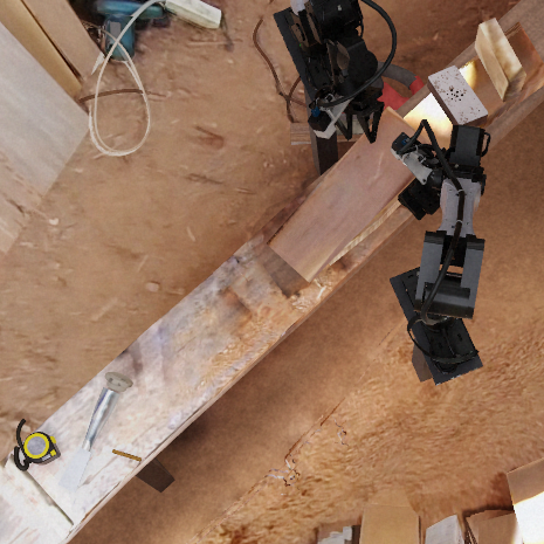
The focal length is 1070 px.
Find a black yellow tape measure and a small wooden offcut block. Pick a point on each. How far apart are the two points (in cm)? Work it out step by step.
Black yellow tape measure: at (45, 445), depth ≈ 194.8 cm
Small wooden offcut block: at (503, 75), depth ≈ 203.0 cm
Gap across the image ≈ 109.9 cm
Depth gap = 203.0 − 194.8 = 8.2 cm
Total distance = √(gap across the image² + depth gap²) = √(109.9² + 8.2²) = 110.2 cm
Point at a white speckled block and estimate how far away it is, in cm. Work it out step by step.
Position in the image: (459, 101)
Edges: (442, 109), (472, 89)
Size in the image = √((472 − 442)² + (109 − 89)²) = 36 px
Real size ≈ 6.9 cm
Depth = focal length × real size / size in the image = 1070 × 6.9 / 36 = 205.1 cm
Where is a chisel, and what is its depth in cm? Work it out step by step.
Position in the image: (108, 404)
Edges: (66, 488), (112, 390)
Size in the image = √((112 − 66)² + (488 − 390)²) = 108 px
Real size ≈ 19.9 cm
Depth = focal length × real size / size in the image = 1070 × 19.9 / 108 = 197.2 cm
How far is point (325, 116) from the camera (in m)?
1.940
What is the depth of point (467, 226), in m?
1.632
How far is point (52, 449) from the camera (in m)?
1.946
